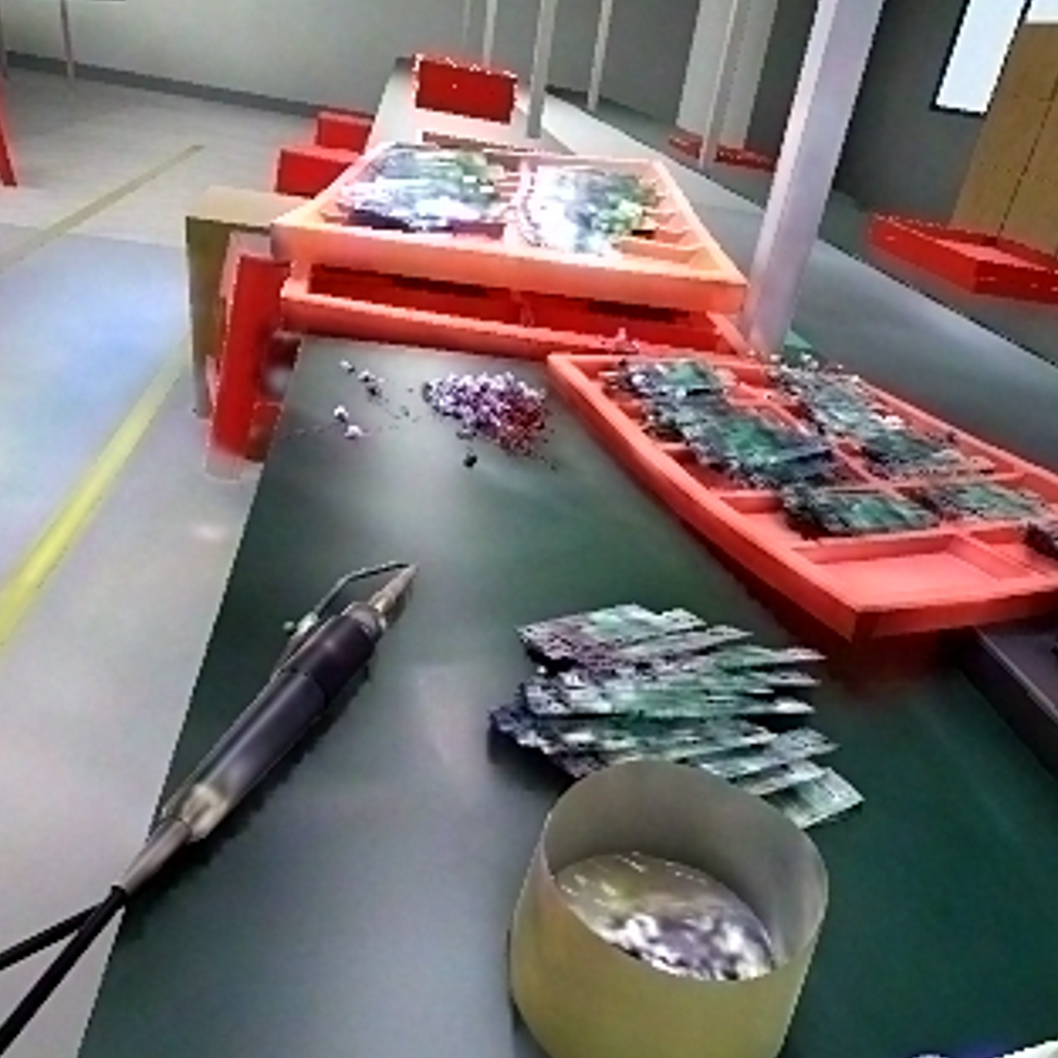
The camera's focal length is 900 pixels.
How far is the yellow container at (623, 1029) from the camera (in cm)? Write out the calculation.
Actual size ≈ 7.3 cm
Edge pixels: (522, 889), (803, 982)
Apparent size = √((803 − 522)² + (982 − 889)²) = 296 px
Distance from the camera = focal length × actual size / apparent size = 900 × 7.3 / 296 = 22.2 cm
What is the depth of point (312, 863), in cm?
27.5
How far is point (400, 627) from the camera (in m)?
0.389
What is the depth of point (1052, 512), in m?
0.571
